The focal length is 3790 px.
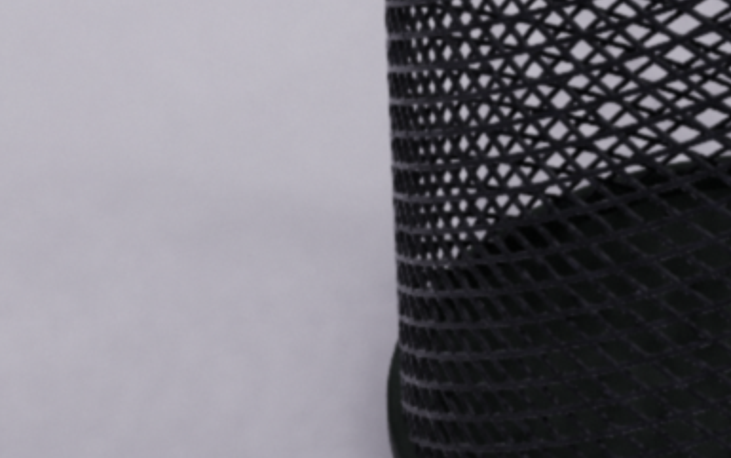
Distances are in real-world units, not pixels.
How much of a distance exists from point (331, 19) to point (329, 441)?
0.270 feet

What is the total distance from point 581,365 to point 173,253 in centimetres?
8.7

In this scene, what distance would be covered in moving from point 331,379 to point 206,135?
0.162 feet

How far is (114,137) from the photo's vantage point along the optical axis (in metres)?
0.435

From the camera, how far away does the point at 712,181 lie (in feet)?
1.362

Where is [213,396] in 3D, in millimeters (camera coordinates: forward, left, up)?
(394, 16, -17)

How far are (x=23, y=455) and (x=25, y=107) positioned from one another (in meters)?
0.066

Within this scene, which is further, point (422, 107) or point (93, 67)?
point (93, 67)

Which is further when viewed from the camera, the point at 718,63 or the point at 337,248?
the point at 337,248

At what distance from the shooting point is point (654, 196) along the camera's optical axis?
0.325m

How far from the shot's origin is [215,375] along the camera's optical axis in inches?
15.62

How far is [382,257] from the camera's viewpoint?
16.27 inches

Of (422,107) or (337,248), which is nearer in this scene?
(422,107)

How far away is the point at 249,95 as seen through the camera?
44.1 centimetres

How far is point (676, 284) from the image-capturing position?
0.329m

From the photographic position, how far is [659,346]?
1.284 feet

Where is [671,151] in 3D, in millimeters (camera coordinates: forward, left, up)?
(322, -26, 7)
